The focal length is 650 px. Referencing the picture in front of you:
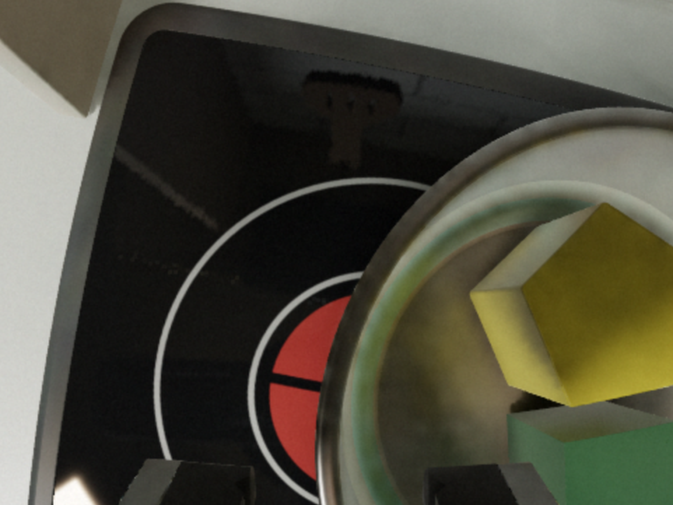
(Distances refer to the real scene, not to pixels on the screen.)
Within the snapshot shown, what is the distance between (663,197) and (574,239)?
0.146ft

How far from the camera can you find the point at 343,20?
16.6 centimetres

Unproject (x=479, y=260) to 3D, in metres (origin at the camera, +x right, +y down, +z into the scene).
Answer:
(0.035, 0.002, 0.158)

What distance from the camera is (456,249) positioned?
0.519 feet

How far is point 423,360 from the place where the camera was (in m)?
0.156

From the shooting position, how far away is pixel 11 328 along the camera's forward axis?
15.5cm

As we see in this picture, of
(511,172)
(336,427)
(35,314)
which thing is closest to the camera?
(336,427)

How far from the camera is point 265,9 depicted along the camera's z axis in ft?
0.543

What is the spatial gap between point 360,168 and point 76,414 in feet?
0.311

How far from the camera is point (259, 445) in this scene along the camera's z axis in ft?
0.502

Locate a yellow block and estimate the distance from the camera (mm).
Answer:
[571, 286], 117 mm

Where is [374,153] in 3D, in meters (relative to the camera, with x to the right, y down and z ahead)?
(0.009, -0.025, 0.160)

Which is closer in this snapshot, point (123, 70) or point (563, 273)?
point (563, 273)

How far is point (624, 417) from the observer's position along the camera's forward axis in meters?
0.130

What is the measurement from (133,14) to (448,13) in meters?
0.087

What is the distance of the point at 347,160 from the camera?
160mm

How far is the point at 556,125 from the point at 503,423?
80 mm

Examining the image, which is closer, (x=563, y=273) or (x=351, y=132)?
(x=563, y=273)
